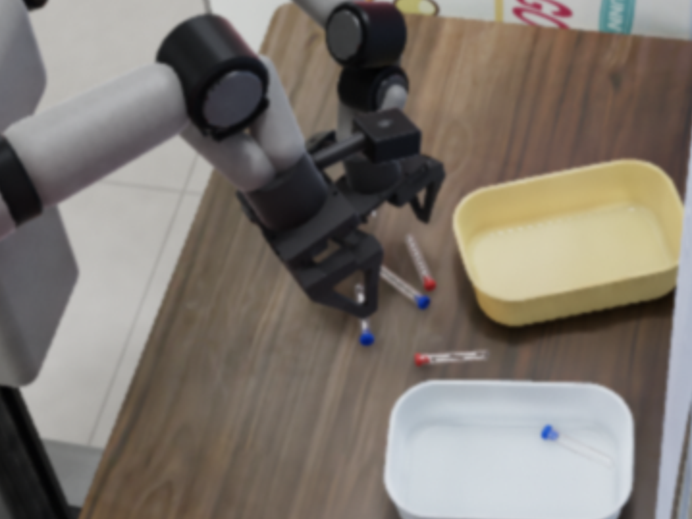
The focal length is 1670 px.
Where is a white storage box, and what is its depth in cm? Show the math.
Pixel: (488, 438)
Edge pixels: (385, 457), (632, 464)
Span in pixels = √((632 - 385)² + (464 - 457)²) = 247 px
Actual span ≈ 24.5 cm
Distance = focal length · actual span / span in pixels = 1670 · 24.5 / 247 = 165.6 cm
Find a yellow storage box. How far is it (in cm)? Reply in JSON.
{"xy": [592, 257], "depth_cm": 186.3}
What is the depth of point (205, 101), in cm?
113.6
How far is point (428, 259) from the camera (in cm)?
188.6
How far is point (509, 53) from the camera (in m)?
2.06
